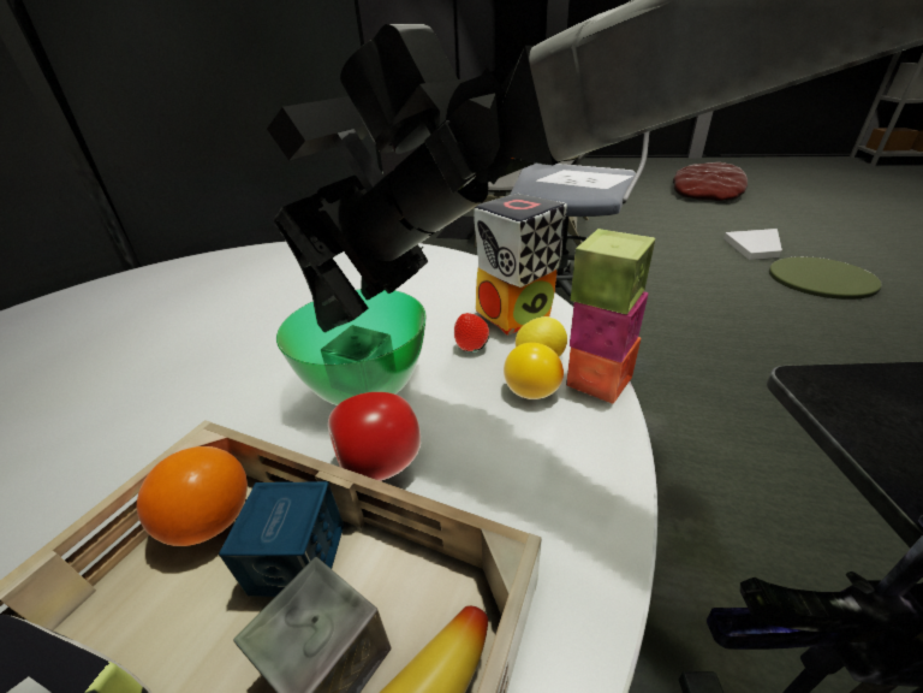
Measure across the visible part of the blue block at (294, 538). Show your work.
Real size ≈ 7.9 cm
Edge pixels: (225, 540), (340, 538)
Size in pixels = sqrt((340 - 225)^2 + (540 - 538)^2) = 115 px
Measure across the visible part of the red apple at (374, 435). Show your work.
Real size ≈ 6.9 cm
Edge pixels: (334, 449), (418, 421)
Size in pixels = sqrt((418 - 334)^2 + (449 - 421)^2) = 89 px
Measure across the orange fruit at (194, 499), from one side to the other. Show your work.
Real size ≈ 6.7 cm
Edge pixels: (166, 457), (217, 534)
Size in pixels = sqrt((217 - 166)^2 + (534 - 457)^2) = 92 px
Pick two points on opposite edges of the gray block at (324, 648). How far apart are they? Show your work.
Real size ≈ 7.3 cm
Edge pixels: (274, 598), (364, 687)
Size in pixels = sqrt((364 - 274)^2 + (687 - 598)^2) = 127 px
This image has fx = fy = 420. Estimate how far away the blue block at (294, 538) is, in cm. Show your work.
Distance from the camera = focal length * real size / size in pixels = 420 * 7.9 / 115 = 28.9 cm
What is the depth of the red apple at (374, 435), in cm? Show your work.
Distance from the camera = focal length * real size / size in pixels = 420 * 6.9 / 89 = 32.6 cm
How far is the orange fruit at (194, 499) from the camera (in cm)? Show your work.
Distance from the camera = focal length * real size / size in pixels = 420 * 6.7 / 92 = 30.6 cm
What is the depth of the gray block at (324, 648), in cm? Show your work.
Distance from the camera = focal length * real size / size in pixels = 420 * 7.3 / 127 = 24.1 cm
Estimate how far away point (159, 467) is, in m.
0.302
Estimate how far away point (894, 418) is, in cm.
32.9
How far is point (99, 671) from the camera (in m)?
0.190
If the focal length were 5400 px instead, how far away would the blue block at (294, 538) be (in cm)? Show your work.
Distance from the camera = focal length * real size / size in pixels = 5400 * 7.9 / 115 = 371.0 cm
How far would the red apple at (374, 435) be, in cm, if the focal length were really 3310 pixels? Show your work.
Distance from the camera = focal length * real size / size in pixels = 3310 * 6.9 / 89 = 256.6 cm
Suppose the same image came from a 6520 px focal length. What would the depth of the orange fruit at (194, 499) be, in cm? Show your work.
Distance from the camera = focal length * real size / size in pixels = 6520 * 6.7 / 92 = 474.8 cm
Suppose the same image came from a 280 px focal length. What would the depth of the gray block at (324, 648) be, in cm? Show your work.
Distance from the camera = focal length * real size / size in pixels = 280 * 7.3 / 127 = 16.1 cm
